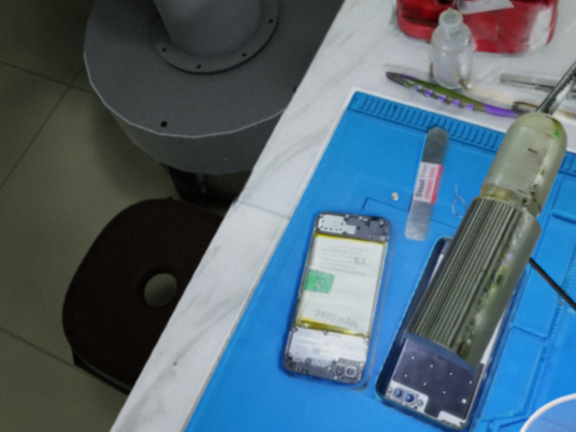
Operator: Which of pixel (219, 53) or pixel (544, 342) is the shorter distance from the camera?
(a) pixel (219, 53)
(b) pixel (544, 342)
Robot: (b)
Operator: Report the depth value at the opened phone at (337, 272).
(a) 28 cm
(b) 62 cm
Robot: (b)
Operator: How far from pixel (358, 358) is the opened phone at (337, 272)?
(a) 8 cm
(b) 11 cm
Robot: (a)
Operator: Pixel (501, 328) — depth?
(a) 17 cm
(b) 31 cm
(c) 58 cm
(d) 9 cm
Robot: (c)
Operator: At what distance from the camera does pixel (522, 178) appear?
(a) 40 cm
(b) 66 cm
(c) 110 cm
(d) 24 cm
Robot: (a)
Operator: Distance, pixel (385, 198) to pixel (522, 178)?
(a) 13 cm
(b) 6 cm
(c) 26 cm
(d) 3 cm
Robot: (c)
Operator: Determine whether pixel (358, 358) or pixel (319, 0) is closer to the camera.
(a) pixel (358, 358)
(b) pixel (319, 0)
Robot: (a)
